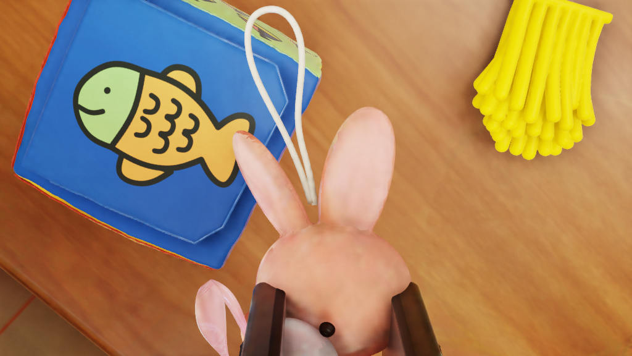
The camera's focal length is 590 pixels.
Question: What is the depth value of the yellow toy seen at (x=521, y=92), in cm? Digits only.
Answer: 23.6

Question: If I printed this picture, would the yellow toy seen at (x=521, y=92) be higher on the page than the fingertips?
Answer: yes

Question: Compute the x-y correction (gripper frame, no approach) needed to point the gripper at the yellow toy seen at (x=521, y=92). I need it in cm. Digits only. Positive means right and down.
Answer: (7.8, -3.1)

